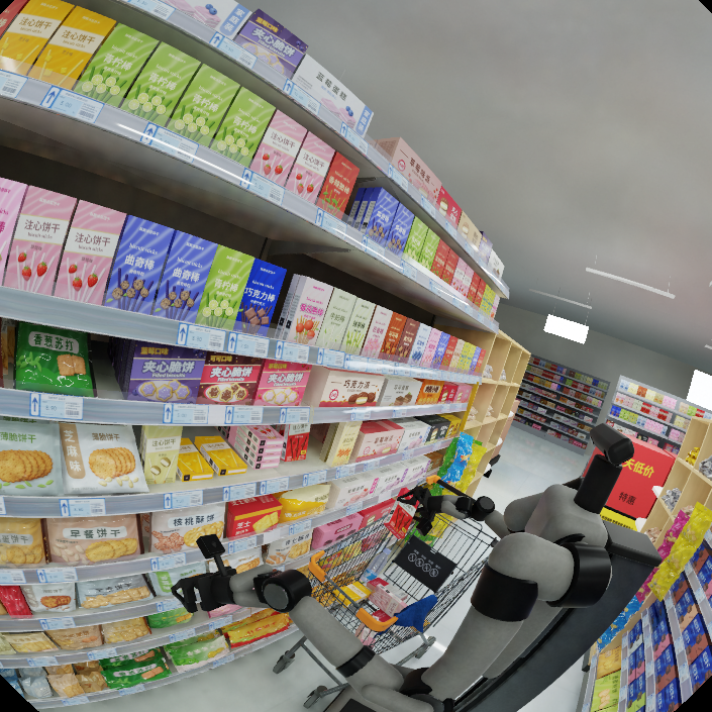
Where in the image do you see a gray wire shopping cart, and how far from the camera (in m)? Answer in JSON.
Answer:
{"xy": [415, 551], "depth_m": 1.201}

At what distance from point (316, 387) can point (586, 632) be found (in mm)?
846

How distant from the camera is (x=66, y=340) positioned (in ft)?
1.325

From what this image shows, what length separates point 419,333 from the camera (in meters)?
1.097

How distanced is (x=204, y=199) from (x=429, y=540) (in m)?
2.005

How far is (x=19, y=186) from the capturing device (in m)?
0.240

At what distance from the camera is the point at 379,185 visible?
0.794 metres

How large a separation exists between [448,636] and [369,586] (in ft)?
2.563

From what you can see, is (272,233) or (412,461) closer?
(272,233)

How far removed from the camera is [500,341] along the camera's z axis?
6.711ft

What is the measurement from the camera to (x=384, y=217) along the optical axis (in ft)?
2.608

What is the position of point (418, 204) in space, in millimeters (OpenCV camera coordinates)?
(171, -412, 837)

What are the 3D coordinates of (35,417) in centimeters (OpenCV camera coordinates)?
(-47.9, 9.8, 33.3)

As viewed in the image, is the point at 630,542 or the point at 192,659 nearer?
the point at 630,542

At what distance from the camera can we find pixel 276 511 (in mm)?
848

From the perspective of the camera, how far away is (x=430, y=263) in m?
1.014

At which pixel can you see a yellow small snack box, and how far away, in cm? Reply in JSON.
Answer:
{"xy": [216, 452], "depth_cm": 78.2}

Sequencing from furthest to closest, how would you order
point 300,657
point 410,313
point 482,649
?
point 410,313 → point 300,657 → point 482,649

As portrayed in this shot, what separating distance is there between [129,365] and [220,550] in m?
0.368
